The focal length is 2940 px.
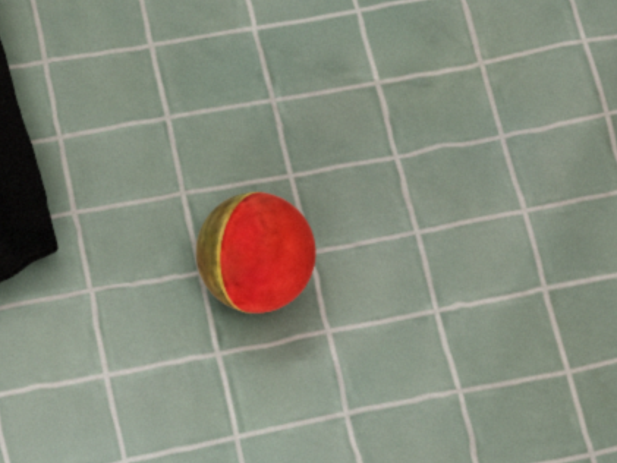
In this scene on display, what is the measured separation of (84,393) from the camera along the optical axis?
3.877 feet

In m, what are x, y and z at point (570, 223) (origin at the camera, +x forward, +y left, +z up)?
(1.223, -0.109, 0.003)

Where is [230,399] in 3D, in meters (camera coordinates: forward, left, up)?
(1.182, 0.031, -0.068)

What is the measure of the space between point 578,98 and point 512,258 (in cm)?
8.3

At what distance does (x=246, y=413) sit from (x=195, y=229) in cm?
8.8

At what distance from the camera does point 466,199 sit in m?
1.231

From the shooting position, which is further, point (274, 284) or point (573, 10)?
point (573, 10)

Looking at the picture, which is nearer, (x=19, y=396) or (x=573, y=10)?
(x=19, y=396)

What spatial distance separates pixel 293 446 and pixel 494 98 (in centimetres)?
18.6

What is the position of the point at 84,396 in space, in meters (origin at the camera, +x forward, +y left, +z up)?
(1.181, 0.090, -0.066)

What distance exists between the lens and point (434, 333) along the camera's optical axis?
1198 mm

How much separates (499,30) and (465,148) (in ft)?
0.201

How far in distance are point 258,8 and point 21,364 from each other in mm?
199

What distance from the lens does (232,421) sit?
1178 millimetres

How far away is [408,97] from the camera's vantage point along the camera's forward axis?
125.5 centimetres

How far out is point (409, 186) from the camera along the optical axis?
1.233 m

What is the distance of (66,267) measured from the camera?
1.208 m

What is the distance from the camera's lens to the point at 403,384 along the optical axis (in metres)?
1.187

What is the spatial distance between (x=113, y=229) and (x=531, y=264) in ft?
0.569

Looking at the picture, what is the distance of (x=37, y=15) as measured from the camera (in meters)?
1.269
